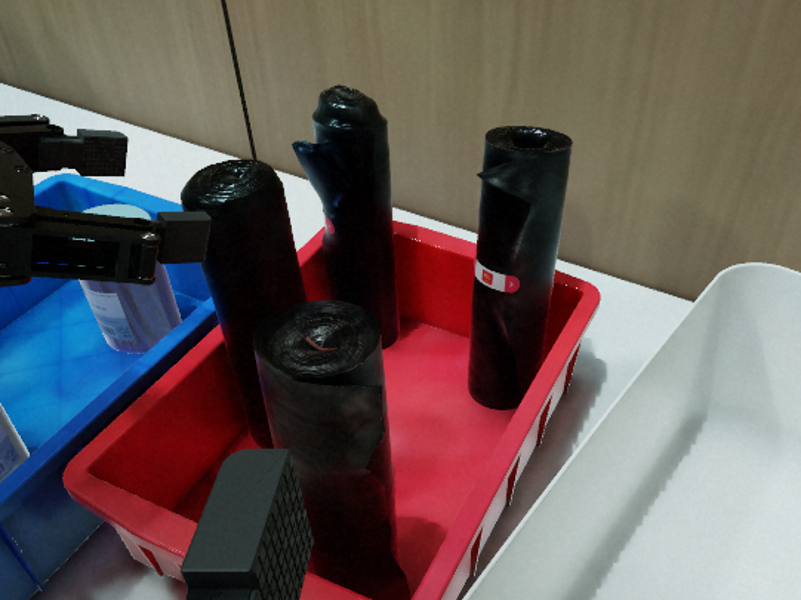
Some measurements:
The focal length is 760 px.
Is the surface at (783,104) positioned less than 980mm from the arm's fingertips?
Yep.
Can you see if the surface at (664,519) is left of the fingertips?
Nope.
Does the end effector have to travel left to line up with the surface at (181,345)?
Yep.
